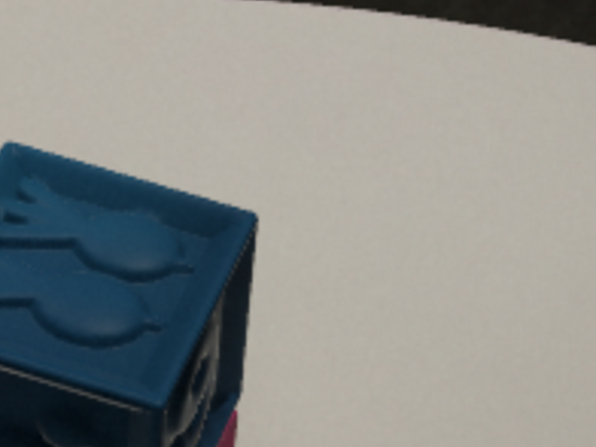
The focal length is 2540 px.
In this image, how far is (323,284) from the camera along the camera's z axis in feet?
2.057

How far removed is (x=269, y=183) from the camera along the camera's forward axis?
0.651 metres

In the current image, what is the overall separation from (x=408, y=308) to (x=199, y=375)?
0.142 m

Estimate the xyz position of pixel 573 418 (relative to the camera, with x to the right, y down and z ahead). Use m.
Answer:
(0.065, 0.046, 0.602)

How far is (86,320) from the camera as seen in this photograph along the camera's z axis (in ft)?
1.535

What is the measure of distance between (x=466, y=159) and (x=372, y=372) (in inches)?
3.16

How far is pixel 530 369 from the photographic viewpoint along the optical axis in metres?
0.612

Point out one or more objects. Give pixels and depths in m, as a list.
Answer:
- blue building block (101,348): 0.466 m

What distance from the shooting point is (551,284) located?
63.3cm

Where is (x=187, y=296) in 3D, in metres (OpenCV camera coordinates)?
(-0.021, 0.014, 0.476)

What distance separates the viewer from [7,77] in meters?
0.672

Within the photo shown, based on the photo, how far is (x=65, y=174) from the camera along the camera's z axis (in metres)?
0.495

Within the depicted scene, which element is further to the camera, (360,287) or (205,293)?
(360,287)

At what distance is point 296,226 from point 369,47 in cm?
7.3

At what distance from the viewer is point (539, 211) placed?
2.137ft

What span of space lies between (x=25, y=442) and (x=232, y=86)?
21.7 cm

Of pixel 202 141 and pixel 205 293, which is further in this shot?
pixel 202 141
